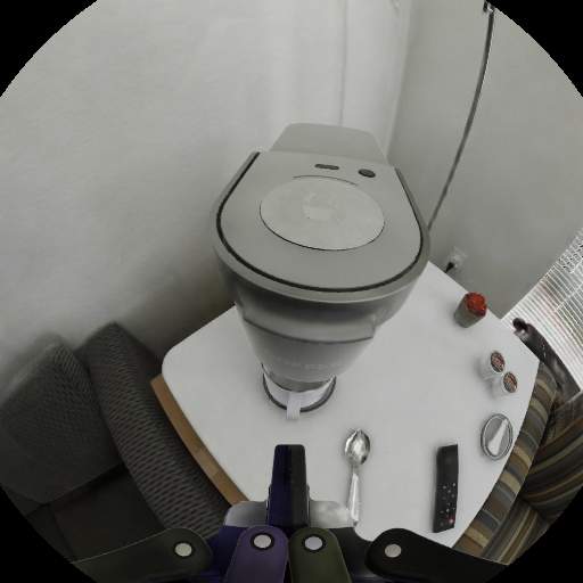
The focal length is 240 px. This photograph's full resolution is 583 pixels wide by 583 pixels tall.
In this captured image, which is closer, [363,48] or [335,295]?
[335,295]

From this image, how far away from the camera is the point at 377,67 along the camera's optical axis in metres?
0.465

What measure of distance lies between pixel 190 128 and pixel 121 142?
5.15 inches

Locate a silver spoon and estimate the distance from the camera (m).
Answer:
(358, 442), 0.296 m

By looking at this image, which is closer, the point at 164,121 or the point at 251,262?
the point at 251,262

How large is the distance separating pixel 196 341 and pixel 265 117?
476mm

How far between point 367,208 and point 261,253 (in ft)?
0.194

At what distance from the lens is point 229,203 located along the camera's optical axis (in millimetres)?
114

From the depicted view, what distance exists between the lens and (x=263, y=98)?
386 mm

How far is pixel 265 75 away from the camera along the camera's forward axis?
34.7 cm

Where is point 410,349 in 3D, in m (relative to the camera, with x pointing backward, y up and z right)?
(-0.389, -0.103, 0.213)

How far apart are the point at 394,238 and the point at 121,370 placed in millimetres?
538

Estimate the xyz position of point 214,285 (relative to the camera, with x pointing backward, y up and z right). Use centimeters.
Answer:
(-67.6, 1.8, -22.3)

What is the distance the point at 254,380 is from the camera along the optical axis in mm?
357

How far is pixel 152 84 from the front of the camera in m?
0.240

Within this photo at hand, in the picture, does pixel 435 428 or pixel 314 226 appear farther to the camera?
pixel 435 428

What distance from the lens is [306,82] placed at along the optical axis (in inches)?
16.05

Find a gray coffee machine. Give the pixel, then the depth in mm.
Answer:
[334,213], 108 mm

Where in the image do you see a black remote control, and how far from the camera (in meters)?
(442, 492), 0.221 meters

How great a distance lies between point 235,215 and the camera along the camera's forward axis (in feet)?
0.352
